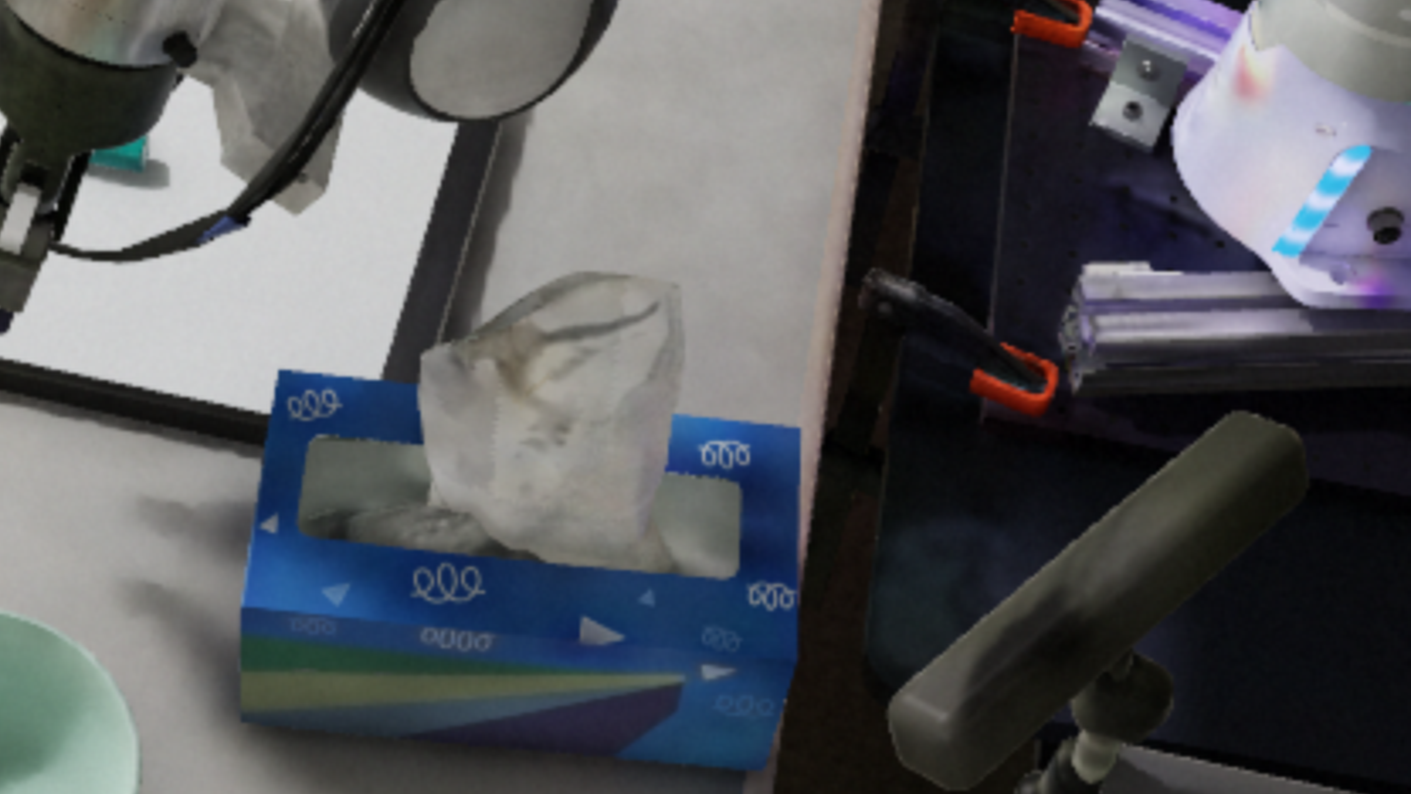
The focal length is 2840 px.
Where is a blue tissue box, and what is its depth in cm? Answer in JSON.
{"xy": [635, 653], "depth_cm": 115.1}
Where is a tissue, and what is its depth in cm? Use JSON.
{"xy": [564, 429], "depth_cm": 113.5}
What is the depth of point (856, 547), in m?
2.23
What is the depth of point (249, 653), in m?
1.16
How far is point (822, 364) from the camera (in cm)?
136.4
